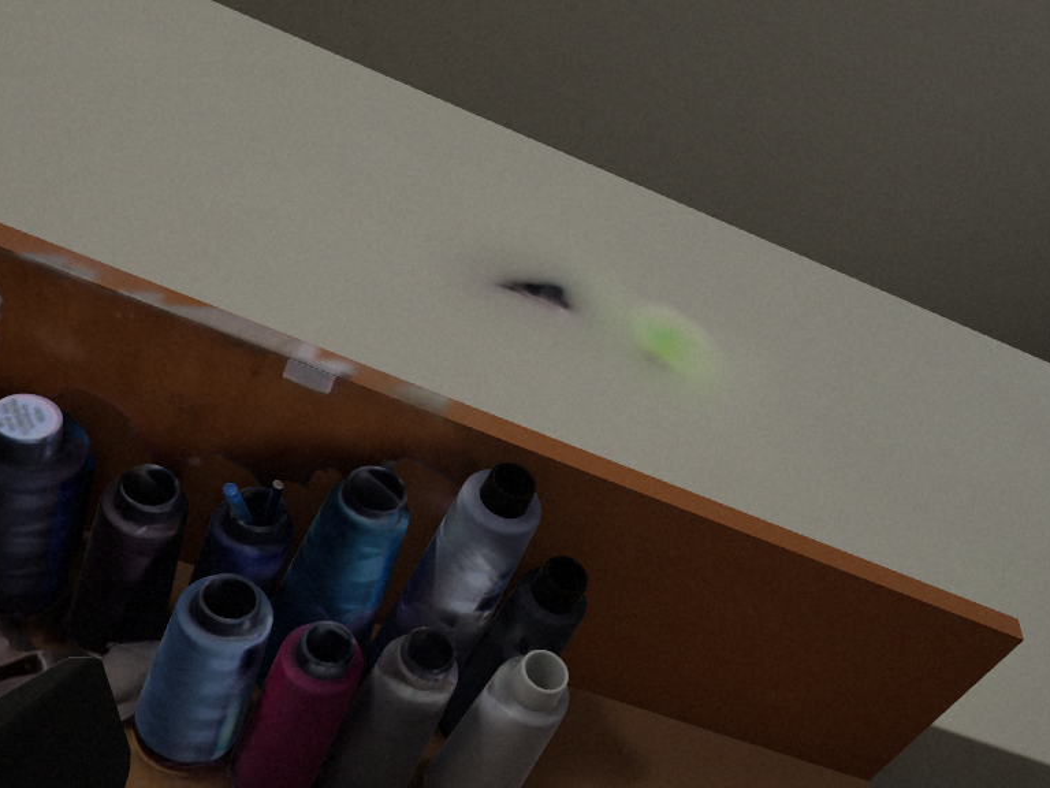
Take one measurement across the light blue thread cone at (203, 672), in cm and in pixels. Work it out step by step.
True span ≈ 5.3 cm
Endpoints: (155, 656), (254, 689)
Span in pixels = sqrt((254 - 155)^2 + (689 - 656)^2) = 104 px
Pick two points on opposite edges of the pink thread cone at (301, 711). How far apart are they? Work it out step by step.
True span ≈ 4.4 cm
Endpoints: (259, 693), (337, 727)
Span in pixels = sqrt((337 - 259)^2 + (727 - 693)^2) = 85 px
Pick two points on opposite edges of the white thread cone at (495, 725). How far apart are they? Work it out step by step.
True span ≈ 4.7 cm
Endpoints: (470, 707), (538, 756)
Span in pixels = sqrt((538 - 470)^2 + (756 - 707)^2) = 84 px
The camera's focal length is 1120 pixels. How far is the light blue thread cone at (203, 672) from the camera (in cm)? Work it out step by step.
Distance from the camera = focal length * true span / span in pixels = 1120 * 5.3 / 104 = 57.1 cm
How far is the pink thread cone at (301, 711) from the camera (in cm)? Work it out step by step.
Distance from the camera = focal length * true span / span in pixels = 1120 * 4.4 / 85 = 58.0 cm
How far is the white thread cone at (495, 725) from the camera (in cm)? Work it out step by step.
Distance from the camera = focal length * true span / span in pixels = 1120 * 4.7 / 84 = 62.7 cm
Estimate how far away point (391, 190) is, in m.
1.012
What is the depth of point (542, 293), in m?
0.997
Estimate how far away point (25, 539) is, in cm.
59.0
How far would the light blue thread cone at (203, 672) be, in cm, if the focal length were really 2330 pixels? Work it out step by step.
Distance from the camera = focal length * true span / span in pixels = 2330 * 5.3 / 104 = 118.7 cm
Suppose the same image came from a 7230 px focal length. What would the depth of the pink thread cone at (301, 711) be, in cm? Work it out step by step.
Distance from the camera = focal length * true span / span in pixels = 7230 * 4.4 / 85 = 374.3 cm
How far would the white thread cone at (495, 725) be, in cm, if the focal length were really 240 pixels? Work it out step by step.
Distance from the camera = focal length * true span / span in pixels = 240 * 4.7 / 84 = 13.4 cm
